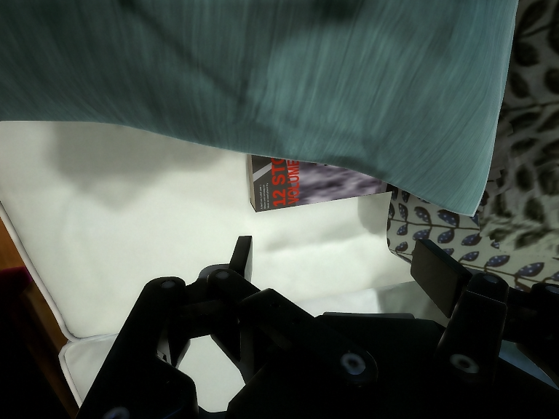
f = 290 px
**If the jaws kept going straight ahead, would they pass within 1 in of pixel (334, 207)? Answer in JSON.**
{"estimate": false}

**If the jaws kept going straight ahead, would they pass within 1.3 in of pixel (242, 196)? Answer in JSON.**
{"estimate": false}

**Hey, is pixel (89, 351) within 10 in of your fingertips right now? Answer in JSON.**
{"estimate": false}

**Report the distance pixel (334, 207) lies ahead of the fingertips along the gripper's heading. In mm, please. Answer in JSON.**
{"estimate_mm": 176}

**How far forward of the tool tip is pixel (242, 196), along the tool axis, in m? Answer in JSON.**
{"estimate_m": 0.142}

